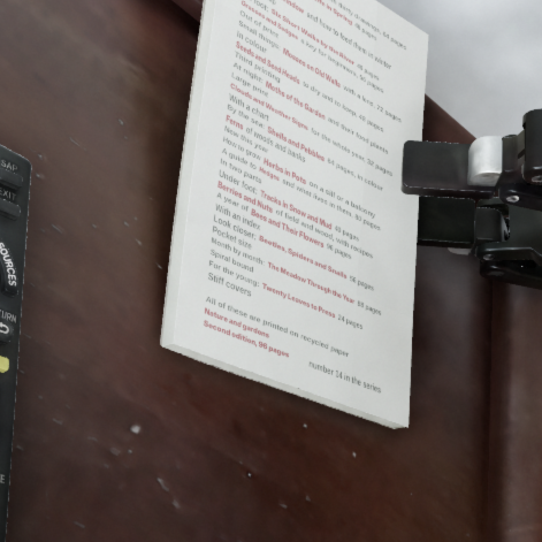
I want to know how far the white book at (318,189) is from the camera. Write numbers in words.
Nineteen inches
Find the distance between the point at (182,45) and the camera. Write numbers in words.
Nineteen inches
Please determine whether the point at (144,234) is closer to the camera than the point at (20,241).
No
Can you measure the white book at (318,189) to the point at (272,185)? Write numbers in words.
One inch
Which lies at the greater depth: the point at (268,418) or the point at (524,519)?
The point at (524,519)
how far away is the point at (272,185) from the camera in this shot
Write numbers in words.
Eighteen inches
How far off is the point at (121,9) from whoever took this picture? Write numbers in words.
Eighteen inches
